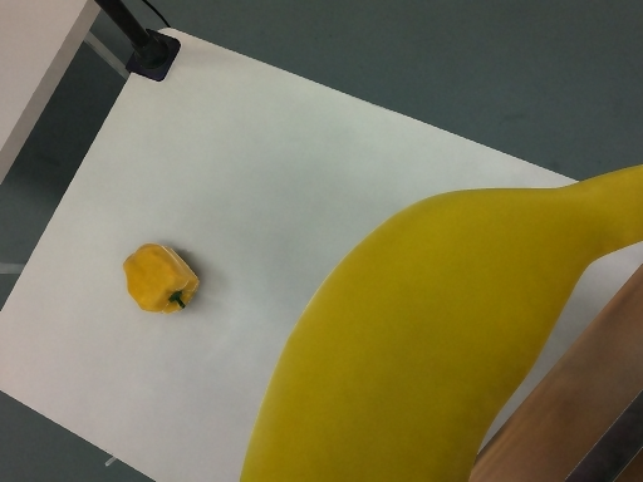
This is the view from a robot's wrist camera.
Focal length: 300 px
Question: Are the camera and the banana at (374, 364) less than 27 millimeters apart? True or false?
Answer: false

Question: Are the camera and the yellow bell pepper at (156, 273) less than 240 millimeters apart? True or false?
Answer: false

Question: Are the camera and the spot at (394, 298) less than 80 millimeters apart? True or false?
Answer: true

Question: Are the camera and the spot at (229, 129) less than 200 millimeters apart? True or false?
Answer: false

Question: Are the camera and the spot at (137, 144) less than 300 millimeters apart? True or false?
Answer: false

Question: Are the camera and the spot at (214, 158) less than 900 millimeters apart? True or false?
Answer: true

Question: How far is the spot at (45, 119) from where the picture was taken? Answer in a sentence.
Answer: It's roughly 1348 millimeters from the lens.

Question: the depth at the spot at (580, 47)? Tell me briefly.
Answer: Roughly 1208 millimeters.

